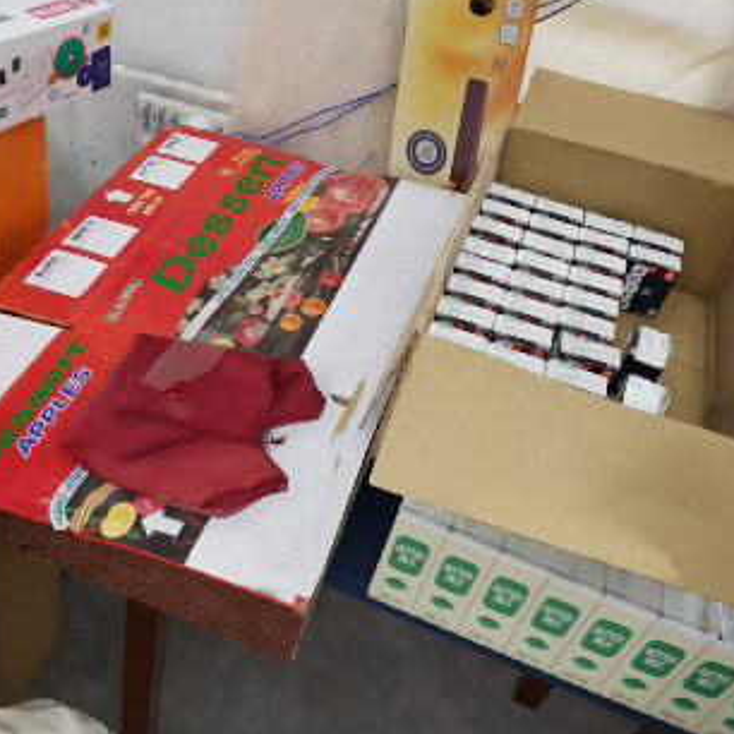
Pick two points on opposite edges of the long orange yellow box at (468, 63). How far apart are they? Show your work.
Real span ~ 13.7 cm
Endpoints: (400, 52), (522, 73)
Span in the image = sqrt((522 - 400)**2 + (73 - 52)**2) = 124 px
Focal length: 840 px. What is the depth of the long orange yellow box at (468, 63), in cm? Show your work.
Distance from the camera = focal length * real span / span in the image = 840 * 13.7 / 124 = 92.8 cm
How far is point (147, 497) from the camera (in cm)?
64.3
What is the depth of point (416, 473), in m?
0.531
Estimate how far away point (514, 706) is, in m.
1.516
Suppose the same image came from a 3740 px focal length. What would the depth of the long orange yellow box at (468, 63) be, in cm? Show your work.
Distance from the camera = focal length * real span / span in the image = 3740 * 13.7 / 124 = 413.2 cm
